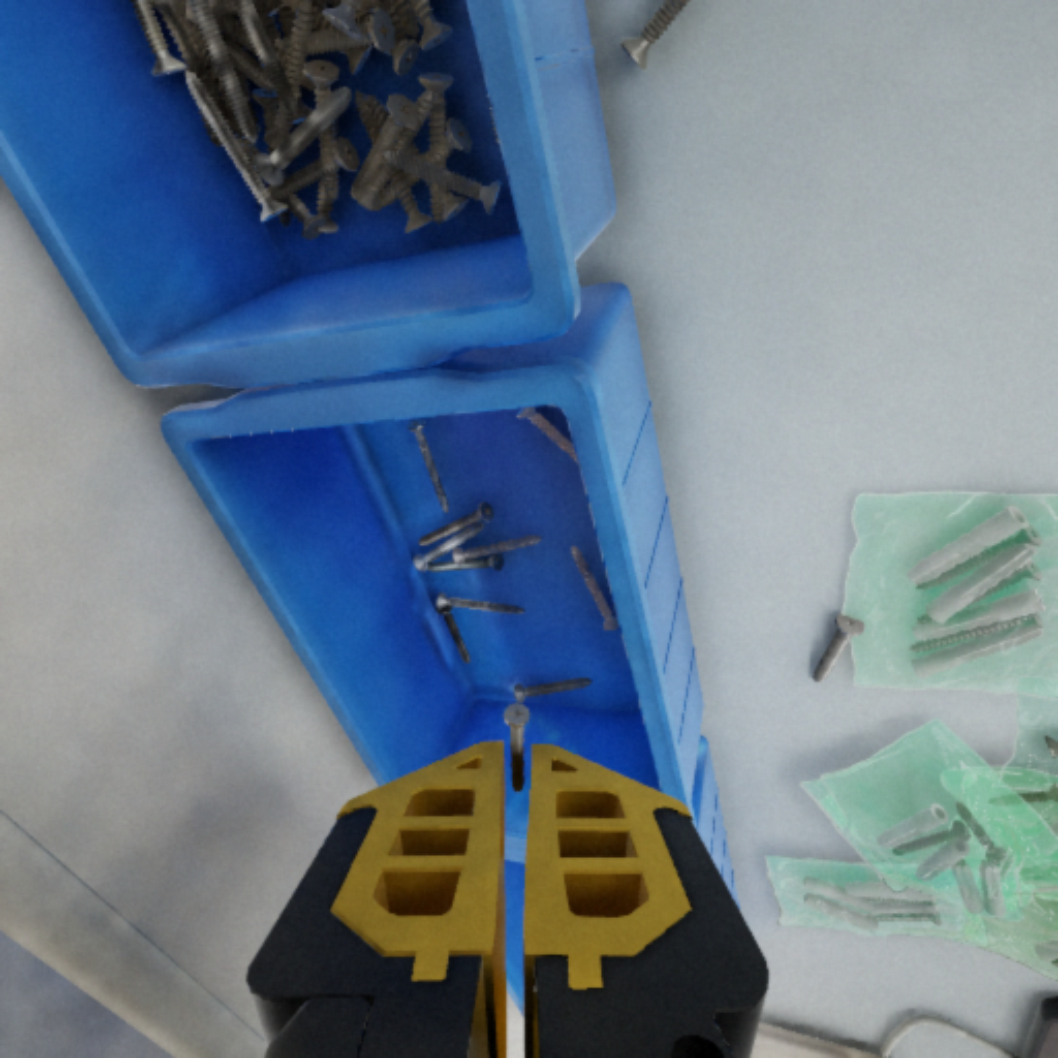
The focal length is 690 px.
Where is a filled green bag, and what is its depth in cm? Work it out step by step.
Location: (912, 800)
Endpoints: (869, 757), (1020, 907)
Apparent size = sqrt((1020 - 869)**2 + (907 - 757)**2) = 213 px
Actual size ~ 6.0 cm
Depth = focal length * actual size / apparent size = 690 * 6.0 / 213 = 19.4 cm
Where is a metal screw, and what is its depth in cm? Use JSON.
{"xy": [519, 711], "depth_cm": 12.9}
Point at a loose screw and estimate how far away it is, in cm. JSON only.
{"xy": [852, 629], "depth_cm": 18.4}
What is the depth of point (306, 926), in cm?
8.1
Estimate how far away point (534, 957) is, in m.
0.08
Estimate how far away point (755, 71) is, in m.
0.12
